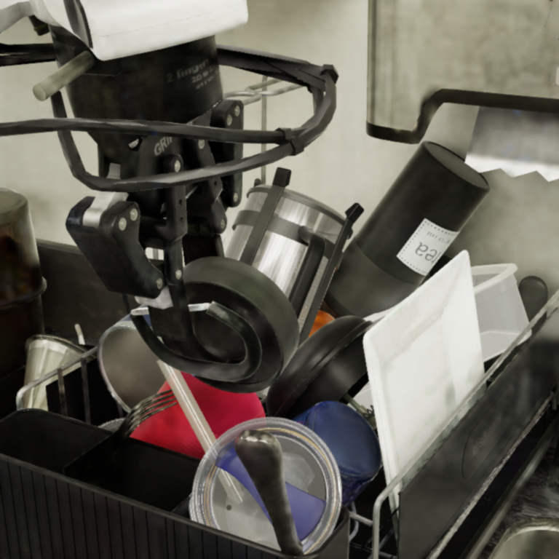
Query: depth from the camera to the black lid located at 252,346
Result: That's 562 mm.
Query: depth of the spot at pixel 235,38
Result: That's 1045 mm.
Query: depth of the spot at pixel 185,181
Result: That's 391 mm.
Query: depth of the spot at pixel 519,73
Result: That's 705 mm.
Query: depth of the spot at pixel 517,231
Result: That's 961 mm.
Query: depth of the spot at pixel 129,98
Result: That's 472 mm.
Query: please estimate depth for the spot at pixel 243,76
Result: It's about 1054 mm away.
